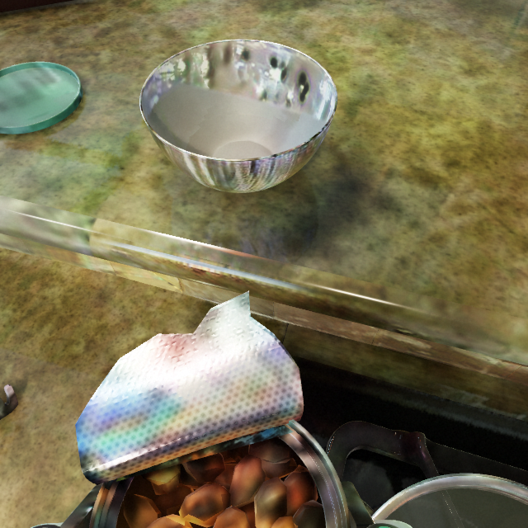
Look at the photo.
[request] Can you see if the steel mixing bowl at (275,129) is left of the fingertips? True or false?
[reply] false
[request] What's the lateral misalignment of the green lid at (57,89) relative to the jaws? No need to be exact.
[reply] Looks like 6 inches to the left.
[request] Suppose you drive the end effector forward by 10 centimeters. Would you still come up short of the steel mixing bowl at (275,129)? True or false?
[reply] true
